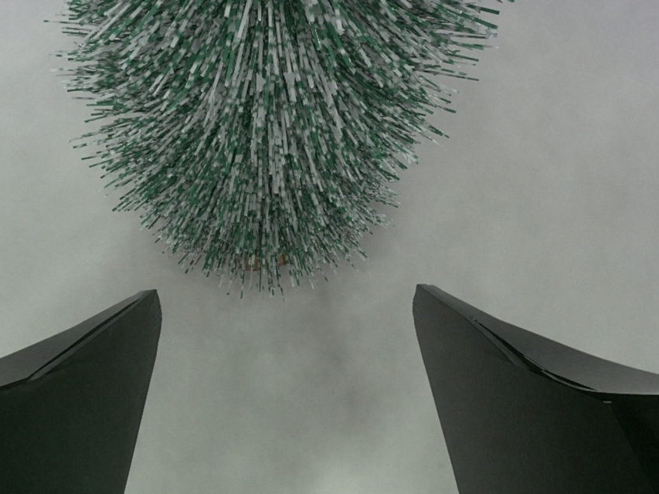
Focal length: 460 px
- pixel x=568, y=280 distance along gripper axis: 6.2 centimetres.
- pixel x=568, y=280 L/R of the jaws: Right.
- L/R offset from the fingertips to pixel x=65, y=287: 11.0 centimetres left.
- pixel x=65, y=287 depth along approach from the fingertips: 5.0 centimetres.
